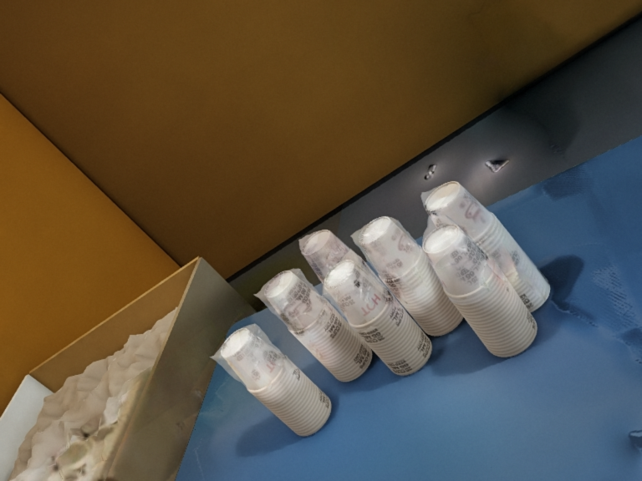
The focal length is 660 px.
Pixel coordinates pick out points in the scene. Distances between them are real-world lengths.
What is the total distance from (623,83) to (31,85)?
1331 mm

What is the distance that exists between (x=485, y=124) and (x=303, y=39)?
1.618 ft

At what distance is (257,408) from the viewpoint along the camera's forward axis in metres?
0.85

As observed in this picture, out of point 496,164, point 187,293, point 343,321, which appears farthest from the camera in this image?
point 496,164

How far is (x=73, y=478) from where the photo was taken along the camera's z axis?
3.129 feet

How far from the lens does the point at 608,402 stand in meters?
0.55

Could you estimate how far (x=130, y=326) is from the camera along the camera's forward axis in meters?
1.22

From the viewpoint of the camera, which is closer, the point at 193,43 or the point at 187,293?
the point at 187,293

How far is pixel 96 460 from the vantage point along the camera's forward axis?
3.107 ft

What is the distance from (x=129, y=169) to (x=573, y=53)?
1.13m

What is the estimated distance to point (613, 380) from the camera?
0.57 meters

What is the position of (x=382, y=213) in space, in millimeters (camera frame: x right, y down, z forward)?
(152, -67, 1628)

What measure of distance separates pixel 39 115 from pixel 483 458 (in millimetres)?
1383

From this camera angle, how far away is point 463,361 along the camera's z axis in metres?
0.69

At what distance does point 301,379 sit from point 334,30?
3.292 ft

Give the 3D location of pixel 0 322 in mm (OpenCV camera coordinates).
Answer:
(-650, 167, 1331)

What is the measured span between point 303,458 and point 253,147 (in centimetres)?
104.5

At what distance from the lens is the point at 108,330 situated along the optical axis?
4.009 feet

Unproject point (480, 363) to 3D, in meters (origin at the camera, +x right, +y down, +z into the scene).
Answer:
(0.163, 0.126, 0.673)

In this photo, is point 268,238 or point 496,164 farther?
point 268,238

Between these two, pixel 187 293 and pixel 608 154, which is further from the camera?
pixel 187 293

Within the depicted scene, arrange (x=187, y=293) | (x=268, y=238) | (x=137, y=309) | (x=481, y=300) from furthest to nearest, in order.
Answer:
(x=268, y=238) > (x=137, y=309) > (x=187, y=293) > (x=481, y=300)

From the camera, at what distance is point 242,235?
178.7 cm
